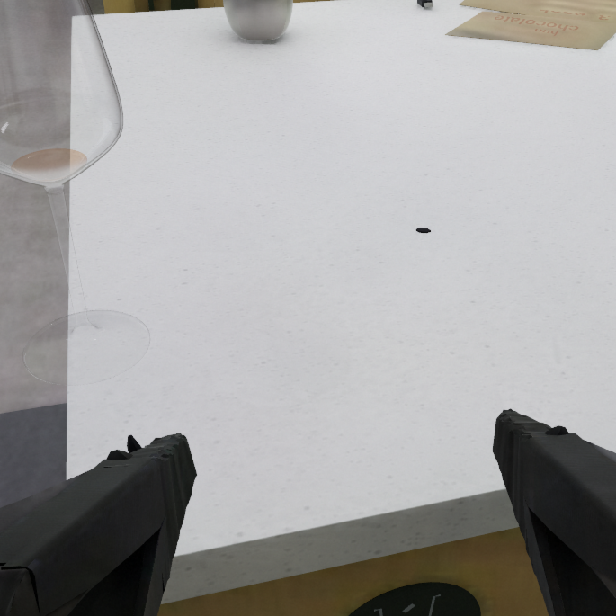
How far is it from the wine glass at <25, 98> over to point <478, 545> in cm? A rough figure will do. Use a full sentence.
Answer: The straight-line distance between the wine glass at <25, 98> and point <478, 545> is 35 cm.
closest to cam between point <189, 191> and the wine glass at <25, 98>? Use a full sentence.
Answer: Point <189, 191> and the wine glass at <25, 98> differ in depth, and the closer of them is the wine glass at <25, 98>.
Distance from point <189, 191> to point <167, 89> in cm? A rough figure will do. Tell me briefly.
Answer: The 3D distance between point <167, 89> and point <189, 191> comes to 26 cm.
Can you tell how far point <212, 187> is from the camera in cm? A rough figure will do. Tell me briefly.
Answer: From the lens, point <212, 187> is about 74 cm away.
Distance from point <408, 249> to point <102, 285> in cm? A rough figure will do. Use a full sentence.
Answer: The real-world distance between point <102, 285> and point <408, 249> is approximately 23 cm.
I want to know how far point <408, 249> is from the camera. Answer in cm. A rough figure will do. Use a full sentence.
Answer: Relative to the camera, point <408, 249> sits at a depth of 65 cm.
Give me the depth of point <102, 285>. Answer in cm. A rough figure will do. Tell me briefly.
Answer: Point <102, 285> has a depth from the camera of 61 cm.
